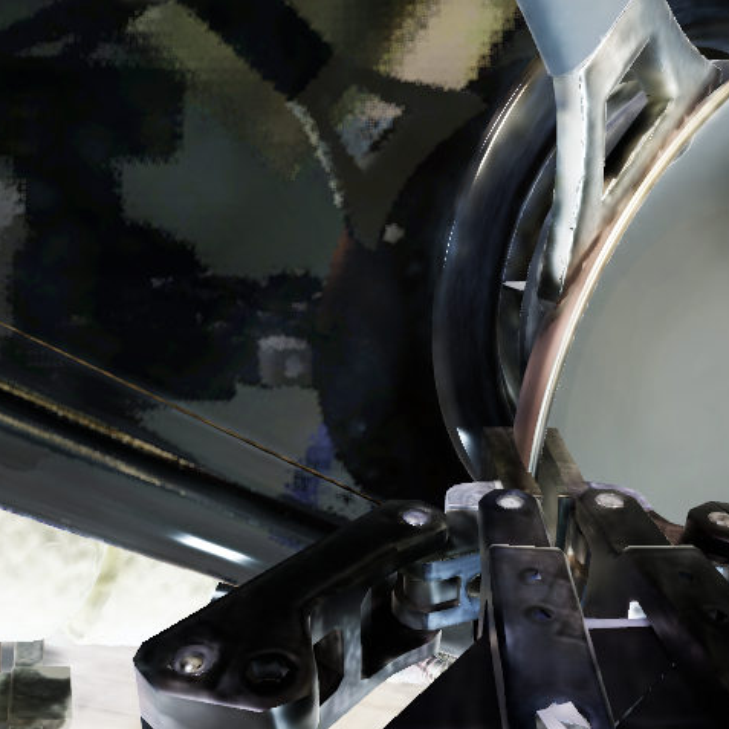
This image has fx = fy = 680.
Prompt: Find which of the surface at 223,460 and the surface at 662,506 lies farther from the camera.
Response: the surface at 662,506

Prompt: When you look at this picture and think about how far things are from the camera, which would you say is nearer, the surface at 254,466 or the surface at 16,505?
Response: the surface at 16,505

Prompt: Depth estimate for the surface at 514,285, please.
Response: 200 mm

Prompt: Compute the depth of the surface at 483,686 in camera coordinates.
Response: 83 mm

Prompt: What is the distance between the surface at 16,505 and the surface at 650,136, measured point to point?
Response: 155 mm

